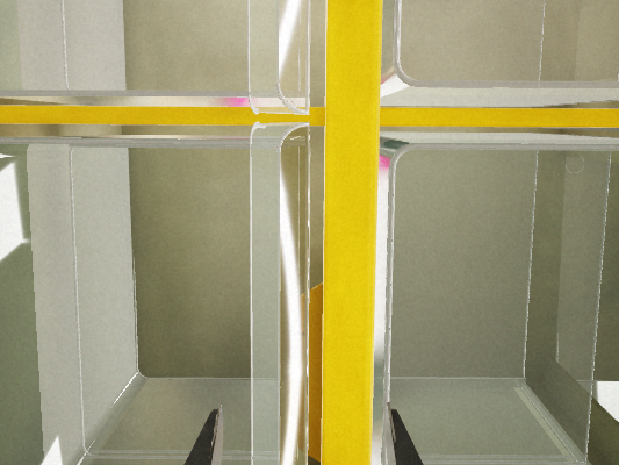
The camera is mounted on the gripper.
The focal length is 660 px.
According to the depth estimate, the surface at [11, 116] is 14.3 cm from the camera.
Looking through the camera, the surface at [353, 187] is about 14.3 cm away.
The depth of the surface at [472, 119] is 14.3 cm.
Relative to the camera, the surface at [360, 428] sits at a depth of 15.2 cm.
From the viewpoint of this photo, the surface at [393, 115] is 14.3 cm away.
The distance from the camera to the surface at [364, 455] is 15.4 cm.
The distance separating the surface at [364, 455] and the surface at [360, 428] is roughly 0.7 cm.
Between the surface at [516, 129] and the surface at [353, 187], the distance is 16.5 cm.
